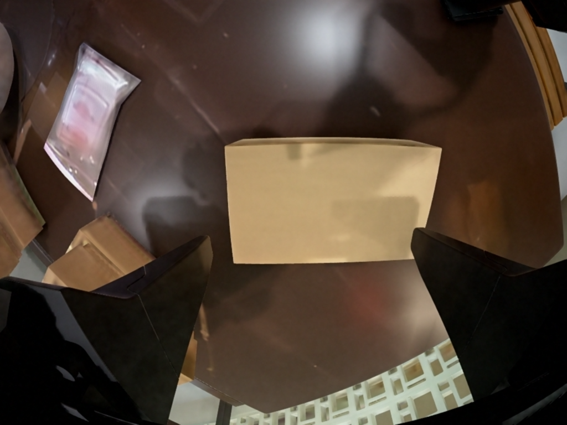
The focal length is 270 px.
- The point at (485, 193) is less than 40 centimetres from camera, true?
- yep
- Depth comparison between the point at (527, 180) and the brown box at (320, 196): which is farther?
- the point at (527, 180)
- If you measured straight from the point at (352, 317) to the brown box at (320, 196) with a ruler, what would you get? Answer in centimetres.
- roughly 17 centimetres
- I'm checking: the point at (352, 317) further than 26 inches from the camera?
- nope
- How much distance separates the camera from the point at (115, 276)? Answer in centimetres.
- roughly 18 centimetres
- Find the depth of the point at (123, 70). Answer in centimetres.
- roughly 16 centimetres
